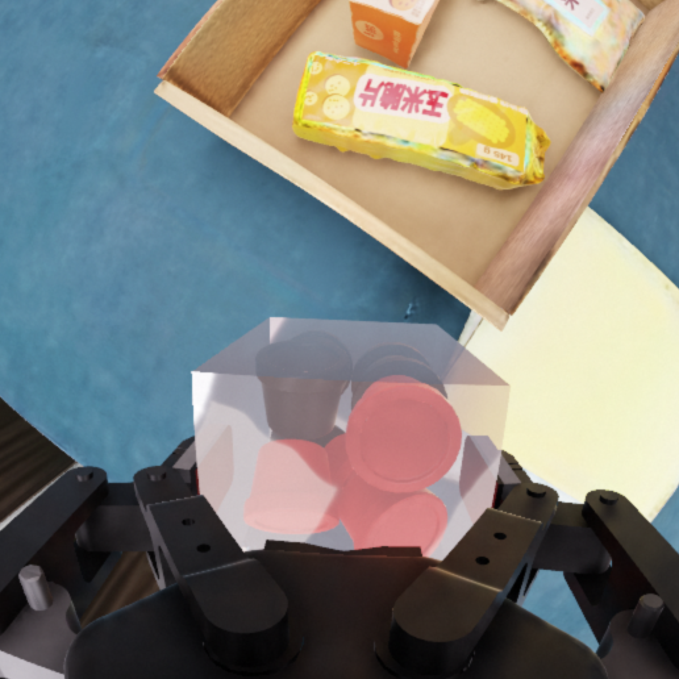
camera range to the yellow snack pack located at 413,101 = 10.9 inches
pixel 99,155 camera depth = 13.5 inches
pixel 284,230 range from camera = 13.8 inches
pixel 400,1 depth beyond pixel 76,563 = 6.0 inches
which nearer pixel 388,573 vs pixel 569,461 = Pixel 388,573
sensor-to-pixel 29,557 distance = 2.5 inches
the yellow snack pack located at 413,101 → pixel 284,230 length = 5.5 inches
